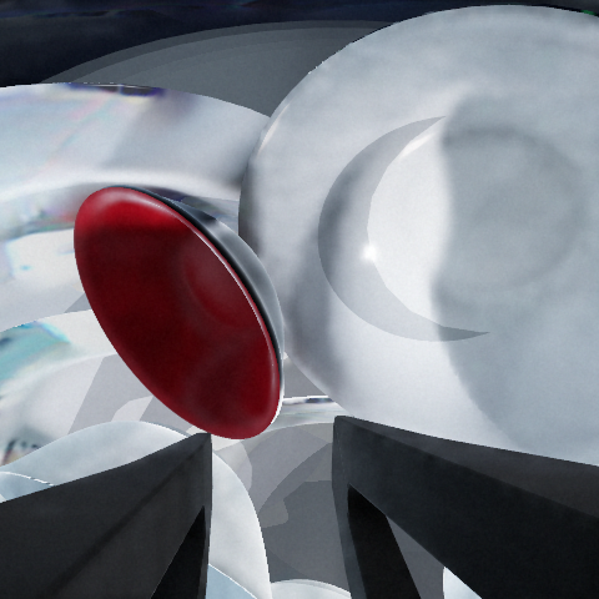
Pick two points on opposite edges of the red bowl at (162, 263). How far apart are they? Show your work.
True span: about 8.7 cm
Edge pixels: (99, 188), (274, 421)
Span in the image = sqrt((274 - 99)^2 + (421 - 188)^2) = 291 px
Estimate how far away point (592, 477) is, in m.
0.037
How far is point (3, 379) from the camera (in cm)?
21.6
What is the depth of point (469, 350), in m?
0.179
